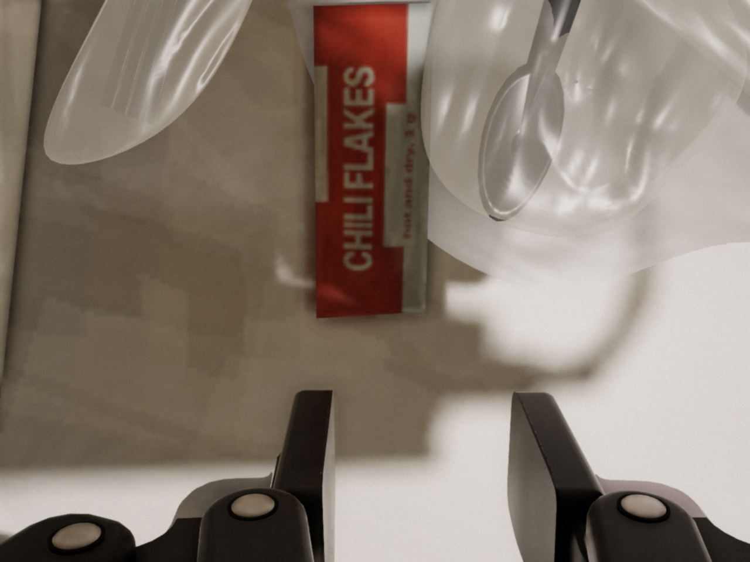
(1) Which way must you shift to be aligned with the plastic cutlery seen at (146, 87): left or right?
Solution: left
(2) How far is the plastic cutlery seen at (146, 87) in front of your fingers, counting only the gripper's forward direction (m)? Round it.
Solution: about 0.03 meters
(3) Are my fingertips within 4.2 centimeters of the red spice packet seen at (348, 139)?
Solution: no
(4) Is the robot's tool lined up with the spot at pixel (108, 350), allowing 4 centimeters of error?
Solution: no
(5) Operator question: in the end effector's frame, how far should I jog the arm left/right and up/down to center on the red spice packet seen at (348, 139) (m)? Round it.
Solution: left: 0.01 meters, up: 0.05 meters
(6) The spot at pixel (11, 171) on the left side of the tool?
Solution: yes
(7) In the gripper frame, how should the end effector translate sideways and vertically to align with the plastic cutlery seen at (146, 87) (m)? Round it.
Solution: left: 0.05 meters, up: 0.06 meters
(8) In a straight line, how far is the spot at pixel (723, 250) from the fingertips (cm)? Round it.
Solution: about 9 centimeters
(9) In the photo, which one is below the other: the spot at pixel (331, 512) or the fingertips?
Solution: the spot at pixel (331, 512)
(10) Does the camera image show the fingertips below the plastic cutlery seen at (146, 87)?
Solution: yes
